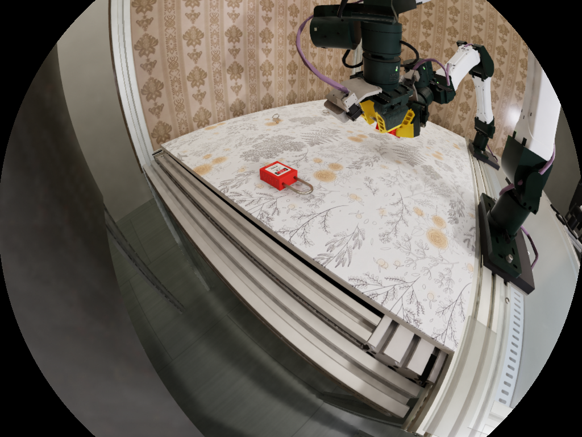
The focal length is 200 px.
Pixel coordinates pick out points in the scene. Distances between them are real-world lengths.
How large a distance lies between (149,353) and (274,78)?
1346mm

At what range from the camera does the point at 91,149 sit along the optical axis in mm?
876

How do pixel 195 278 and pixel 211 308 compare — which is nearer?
pixel 211 308

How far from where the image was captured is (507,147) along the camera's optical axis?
163 millimetres

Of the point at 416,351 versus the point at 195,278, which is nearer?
the point at 416,351

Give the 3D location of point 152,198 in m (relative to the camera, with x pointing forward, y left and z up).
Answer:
(1.502, 1.239, 0.175)

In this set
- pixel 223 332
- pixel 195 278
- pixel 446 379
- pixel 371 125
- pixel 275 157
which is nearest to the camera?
pixel 446 379

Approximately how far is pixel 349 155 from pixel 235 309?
84.8 centimetres

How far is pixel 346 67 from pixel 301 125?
79.3 cm

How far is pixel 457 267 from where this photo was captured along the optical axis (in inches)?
7.56

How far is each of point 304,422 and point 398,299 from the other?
80.3cm

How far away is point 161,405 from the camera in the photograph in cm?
10.5

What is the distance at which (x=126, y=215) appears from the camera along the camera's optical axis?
133.6cm

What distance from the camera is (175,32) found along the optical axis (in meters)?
0.316

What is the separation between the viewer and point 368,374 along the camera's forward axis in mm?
154

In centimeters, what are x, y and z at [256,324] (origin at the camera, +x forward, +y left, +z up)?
(83.8, 16.2, -48.7)

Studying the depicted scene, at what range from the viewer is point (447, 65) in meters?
0.303
